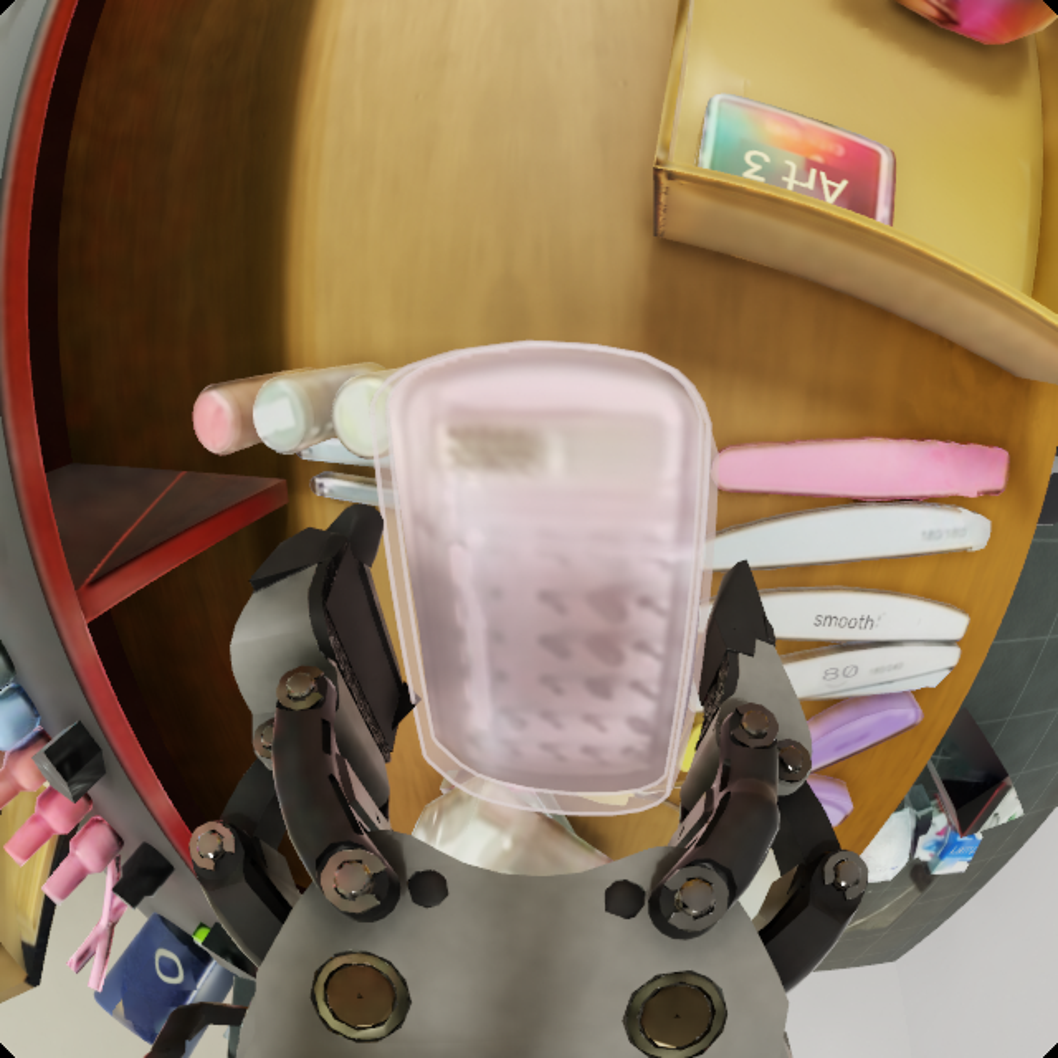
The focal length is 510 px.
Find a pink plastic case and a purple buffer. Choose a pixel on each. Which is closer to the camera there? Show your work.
Pink plastic case: pixel (564, 478), depth ≈ 9.5 cm
Purple buffer: pixel (838, 731), depth ≈ 24.9 cm
Compare the depths: 9.5 < 24.9
Closer to the camera: pink plastic case
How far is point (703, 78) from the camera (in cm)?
16.2
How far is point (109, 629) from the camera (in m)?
0.393
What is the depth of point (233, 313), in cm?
25.4
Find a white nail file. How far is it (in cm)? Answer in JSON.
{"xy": [817, 622], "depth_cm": 24.4}
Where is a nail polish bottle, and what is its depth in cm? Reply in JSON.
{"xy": [45, 820], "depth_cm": 16.9}
